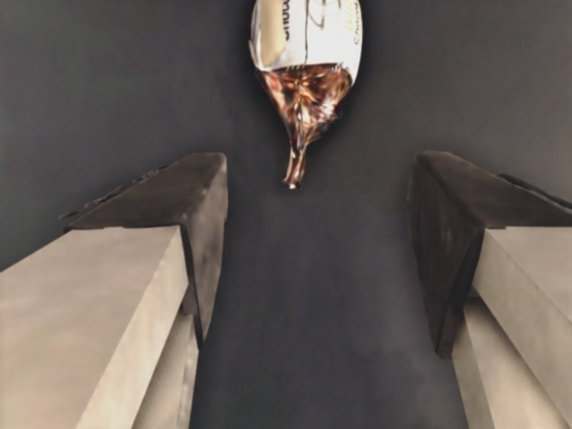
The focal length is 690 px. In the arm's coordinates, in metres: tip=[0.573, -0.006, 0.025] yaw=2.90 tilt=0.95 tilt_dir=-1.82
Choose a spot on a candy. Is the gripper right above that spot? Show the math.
Candy: at (302, 103)
Where the gripper would land: (310, 269)
Offset right in the picture ≈ -0.001 m
Offset up in the picture ≈ 0.031 m
Picture right, in the arm's axes = (cos(yaw), sin(yaw)) = (cos(2.90), sin(2.90)) = (-0.971, 0.239)
Picture up, in the arm's axes = (-sin(yaw), cos(yaw)) = (-0.239, -0.971)
Move = offset right * picture right + offset up * picture up = -0.001 * (-0.971, 0.239) + 0.031 * (-0.239, -0.971) = (-0.006, -0.030) m
New position = tip + move = (0.573, -0.006) + (-0.006, -0.030) = (0.567, -0.036) m
Distance to move = sqrt((-0.006)^2 + (-0.030)^2) = 0.031 m
Lined up (within 0.02 m)? 0.031 >= 0.02, so no
